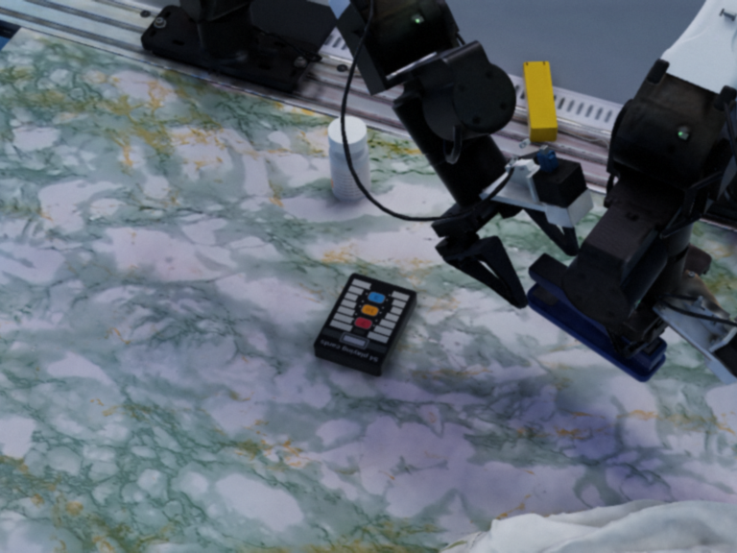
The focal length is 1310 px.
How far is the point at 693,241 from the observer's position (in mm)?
1323

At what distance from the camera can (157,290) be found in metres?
1.31

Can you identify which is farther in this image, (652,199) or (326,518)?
(326,518)

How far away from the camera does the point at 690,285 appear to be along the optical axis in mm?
1040

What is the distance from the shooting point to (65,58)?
5.022 feet

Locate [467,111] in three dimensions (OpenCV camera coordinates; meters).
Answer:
(0.078, -0.129, 1.026)

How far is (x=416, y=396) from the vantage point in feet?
4.01

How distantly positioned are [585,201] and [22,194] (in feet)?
2.11

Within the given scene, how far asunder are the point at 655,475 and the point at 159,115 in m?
0.68

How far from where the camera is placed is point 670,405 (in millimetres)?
1205

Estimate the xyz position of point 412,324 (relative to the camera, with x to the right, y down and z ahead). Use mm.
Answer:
(43, 46, 1275)

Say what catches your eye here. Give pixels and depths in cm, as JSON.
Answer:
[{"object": "yellow box", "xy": [537, 82], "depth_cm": 144.0}]

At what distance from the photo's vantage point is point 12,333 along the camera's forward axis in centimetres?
128.9

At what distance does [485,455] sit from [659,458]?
0.16 m

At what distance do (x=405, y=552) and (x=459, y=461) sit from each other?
10.1 cm

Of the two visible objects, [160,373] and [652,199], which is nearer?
[652,199]

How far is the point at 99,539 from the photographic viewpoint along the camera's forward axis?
3.767 ft

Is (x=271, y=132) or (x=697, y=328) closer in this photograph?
(x=697, y=328)
